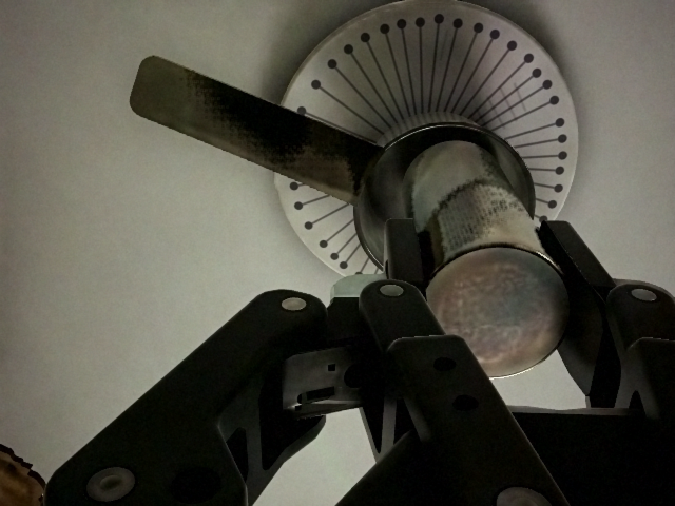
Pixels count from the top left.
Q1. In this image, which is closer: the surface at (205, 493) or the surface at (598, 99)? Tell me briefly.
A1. I'd say the surface at (205, 493).

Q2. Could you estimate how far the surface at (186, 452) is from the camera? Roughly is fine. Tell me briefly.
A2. Close to 0.08 meters.

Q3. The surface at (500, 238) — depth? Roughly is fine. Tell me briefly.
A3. 0.14 meters or so.

